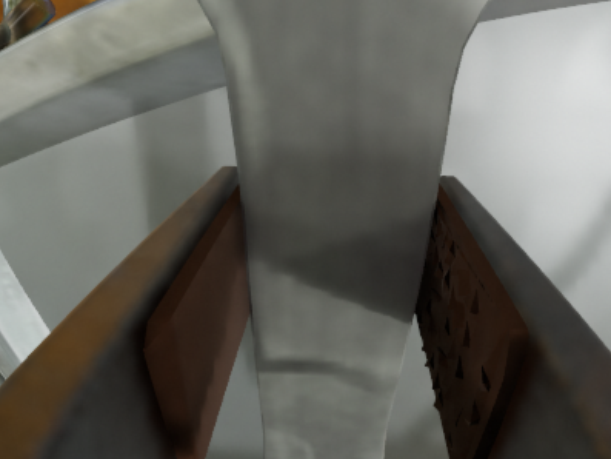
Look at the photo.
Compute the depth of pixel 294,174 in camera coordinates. Maybe 6.7 cm.
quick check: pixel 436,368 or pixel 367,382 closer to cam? Pixel 436,368, by the look of it.
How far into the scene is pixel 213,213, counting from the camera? Estimated at 6.7 cm.
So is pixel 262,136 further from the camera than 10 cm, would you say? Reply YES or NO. NO.
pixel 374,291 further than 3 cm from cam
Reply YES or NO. YES.
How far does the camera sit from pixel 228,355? I'd estimate 6.8 cm.
